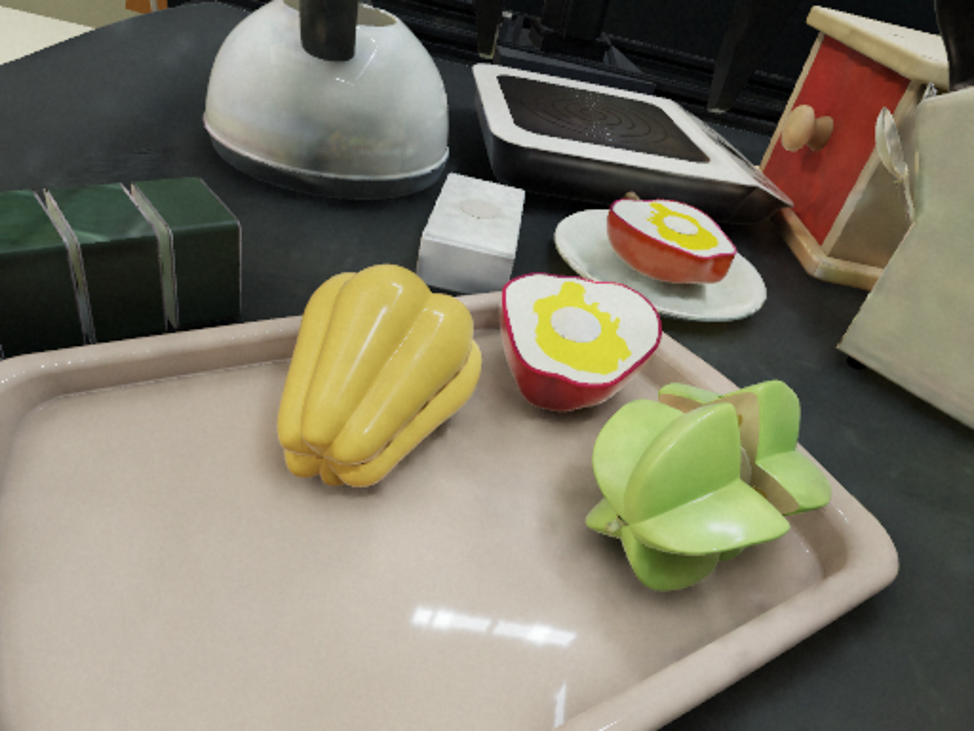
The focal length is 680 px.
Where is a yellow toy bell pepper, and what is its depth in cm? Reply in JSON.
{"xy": [370, 375], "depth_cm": 16.7}
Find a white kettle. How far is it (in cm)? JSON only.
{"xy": [322, 80], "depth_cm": 29.6}
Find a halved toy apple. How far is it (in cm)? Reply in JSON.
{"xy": [567, 364], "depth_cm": 20.6}
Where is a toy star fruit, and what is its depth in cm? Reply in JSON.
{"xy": [640, 455], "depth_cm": 16.4}
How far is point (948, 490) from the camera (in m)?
0.236
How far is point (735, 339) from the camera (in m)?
0.291
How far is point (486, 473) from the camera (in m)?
0.190
